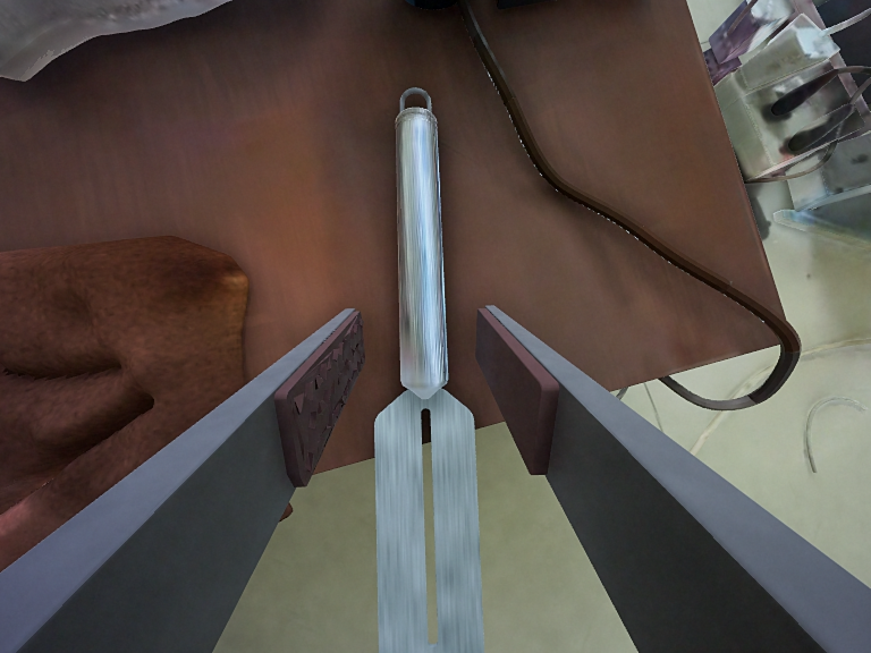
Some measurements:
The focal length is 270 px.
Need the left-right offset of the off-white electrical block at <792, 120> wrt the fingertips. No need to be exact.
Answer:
35 cm to the right
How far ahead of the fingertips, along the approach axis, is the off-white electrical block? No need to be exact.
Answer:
19 cm
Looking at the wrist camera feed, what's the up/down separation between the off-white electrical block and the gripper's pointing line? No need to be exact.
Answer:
14 cm up
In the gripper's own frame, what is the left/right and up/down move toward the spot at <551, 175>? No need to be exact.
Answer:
6 cm to the right and 6 cm up
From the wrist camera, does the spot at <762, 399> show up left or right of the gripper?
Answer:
right
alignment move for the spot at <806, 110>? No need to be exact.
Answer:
36 cm to the right and 15 cm up
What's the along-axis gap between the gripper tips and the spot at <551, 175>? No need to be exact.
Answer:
3 cm
